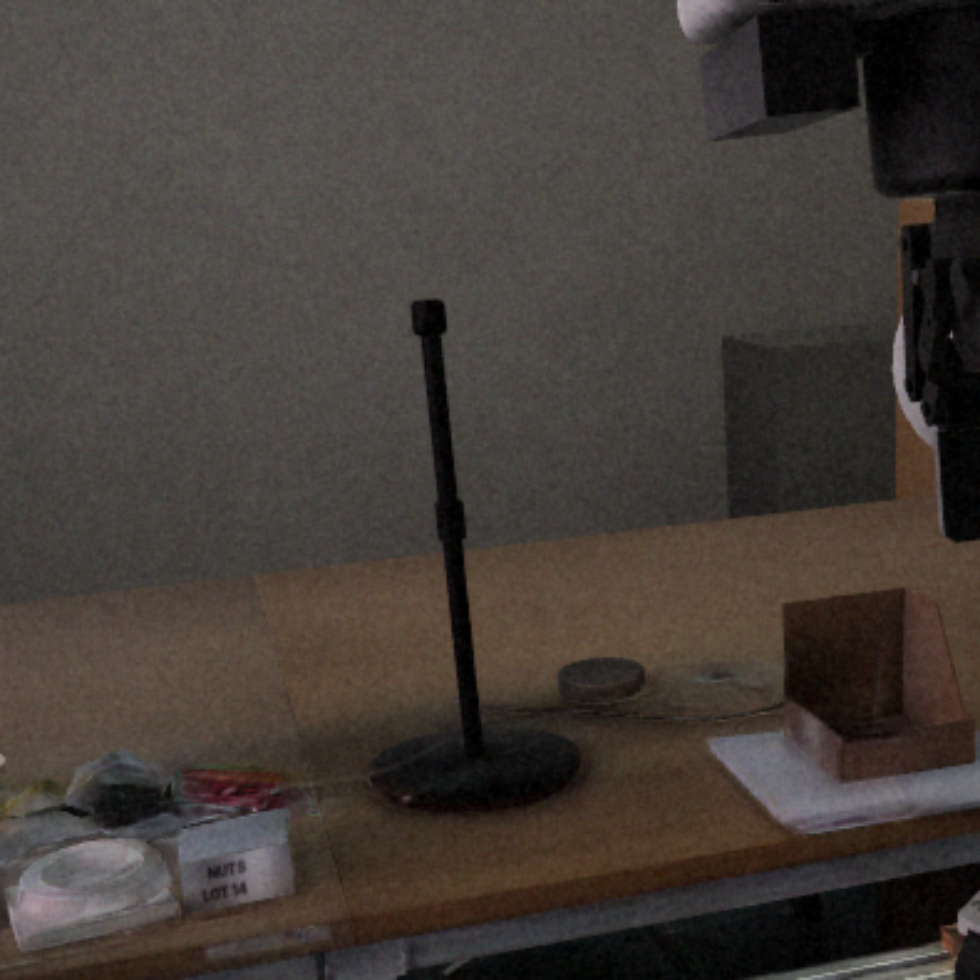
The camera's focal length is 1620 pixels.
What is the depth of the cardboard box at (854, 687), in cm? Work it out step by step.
Physical span: about 16.1 cm
Endpoints: (784, 697), (954, 674)
Apparent span = sqrt((954 - 784)^2 + (697 - 674)^2) = 172 px
Distance from the camera = focal length * physical span / apparent span = 1620 * 16.1 / 172 = 151.6 cm
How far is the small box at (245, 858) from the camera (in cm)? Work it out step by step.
Physical span: about 8.9 cm
Endpoints: (181, 872), (294, 849)
Apparent span = sqrt((294 - 181)^2 + (872 - 849)^2) = 115 px
Distance from the camera = focal length * physical span / apparent span = 1620 * 8.9 / 115 = 125.4 cm
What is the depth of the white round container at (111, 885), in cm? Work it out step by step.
Physical span: about 12.4 cm
Endpoints: (7, 908), (171, 872)
Apparent span = sqrt((171 - 7)^2 + (908 - 872)^2) = 168 px
Distance from the camera = focal length * physical span / apparent span = 1620 * 12.4 / 168 = 119.6 cm
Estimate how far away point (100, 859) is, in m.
1.309
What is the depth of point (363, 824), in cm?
141.4
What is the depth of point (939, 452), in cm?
53.8
